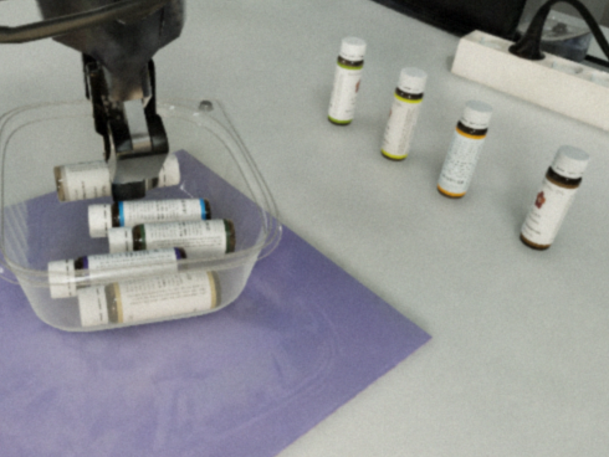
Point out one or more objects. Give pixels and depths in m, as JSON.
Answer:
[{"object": "white bottle", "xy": [70, 181], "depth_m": 0.399}]

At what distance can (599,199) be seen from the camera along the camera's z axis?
21.81 inches

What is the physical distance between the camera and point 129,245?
1.269ft

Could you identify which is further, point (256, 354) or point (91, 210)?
point (91, 210)

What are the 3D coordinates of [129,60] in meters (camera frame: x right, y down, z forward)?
(-0.085, -0.082, 0.311)

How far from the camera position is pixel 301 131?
0.58m

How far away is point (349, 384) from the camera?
1.150ft

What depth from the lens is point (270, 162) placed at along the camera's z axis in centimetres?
53.1

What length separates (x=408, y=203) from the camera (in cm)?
50.9

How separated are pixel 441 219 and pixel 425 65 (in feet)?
1.02

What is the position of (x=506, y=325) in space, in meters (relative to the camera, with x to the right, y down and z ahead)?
(0.128, 0.062, 0.410)

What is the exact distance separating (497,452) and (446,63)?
533 mm

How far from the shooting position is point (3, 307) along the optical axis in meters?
0.36

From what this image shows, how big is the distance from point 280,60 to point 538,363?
17.58 inches

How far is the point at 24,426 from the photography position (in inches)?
11.88

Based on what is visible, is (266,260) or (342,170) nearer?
(266,260)

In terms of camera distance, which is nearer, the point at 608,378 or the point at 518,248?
the point at 608,378

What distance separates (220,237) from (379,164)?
19.9cm
